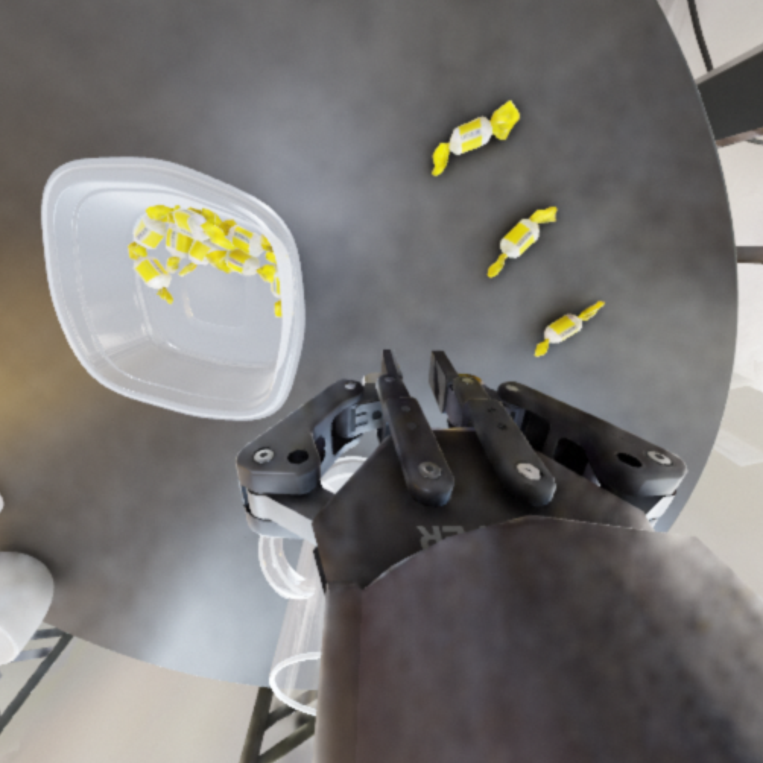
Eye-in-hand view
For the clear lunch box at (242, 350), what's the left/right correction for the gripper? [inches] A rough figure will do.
Left 6 in.
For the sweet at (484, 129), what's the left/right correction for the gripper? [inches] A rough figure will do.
Right 2 in.
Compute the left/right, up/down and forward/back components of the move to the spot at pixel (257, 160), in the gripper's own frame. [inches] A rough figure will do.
Left 4 in, up 5 in, forward 4 in.
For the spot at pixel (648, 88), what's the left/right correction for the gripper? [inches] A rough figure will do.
Right 6 in.
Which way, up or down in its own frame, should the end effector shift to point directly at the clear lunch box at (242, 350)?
Down.
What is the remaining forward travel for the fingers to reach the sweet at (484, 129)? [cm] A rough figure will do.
6 cm.
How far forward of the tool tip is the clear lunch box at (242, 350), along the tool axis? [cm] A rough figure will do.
9 cm.
